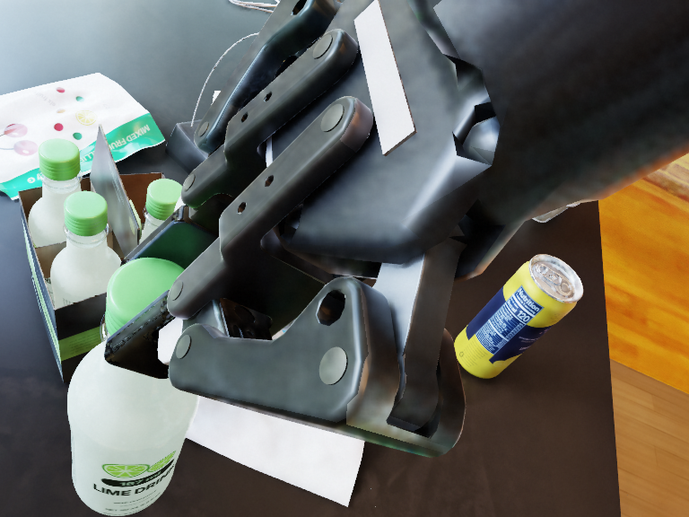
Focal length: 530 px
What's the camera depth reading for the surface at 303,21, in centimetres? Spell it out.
Fourteen centimetres.
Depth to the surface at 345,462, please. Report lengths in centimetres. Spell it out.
Forty-five centimetres.
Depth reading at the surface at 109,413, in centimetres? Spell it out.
Eighteen centimetres.
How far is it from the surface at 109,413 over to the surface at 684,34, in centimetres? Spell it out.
Nineteen centimetres.
